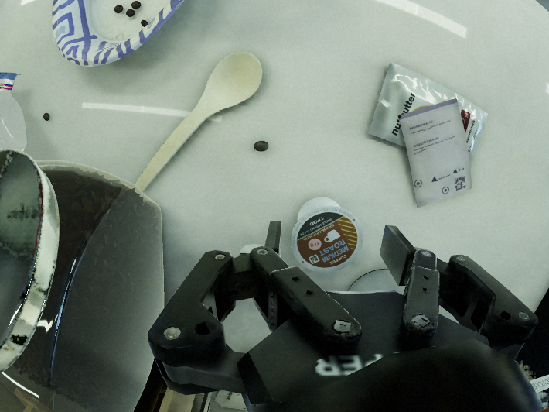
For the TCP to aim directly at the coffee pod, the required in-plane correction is 5 millimetres left and 6 millimetres down.
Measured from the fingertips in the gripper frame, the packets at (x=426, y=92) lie 84 millimetres right, 99 millimetres up and 50 millimetres forward.
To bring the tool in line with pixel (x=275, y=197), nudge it left.
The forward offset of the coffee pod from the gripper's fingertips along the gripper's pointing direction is 8 millimetres.
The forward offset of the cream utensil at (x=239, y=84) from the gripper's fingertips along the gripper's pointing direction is 52 millimetres.
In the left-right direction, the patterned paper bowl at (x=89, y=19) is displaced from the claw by 211 millimetres left.
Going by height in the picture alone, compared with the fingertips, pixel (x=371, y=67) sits higher.
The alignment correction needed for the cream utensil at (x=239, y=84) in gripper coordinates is 64 millimetres left and 99 millimetres up.
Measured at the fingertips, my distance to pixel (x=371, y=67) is 133 millimetres.
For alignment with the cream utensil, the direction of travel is left.
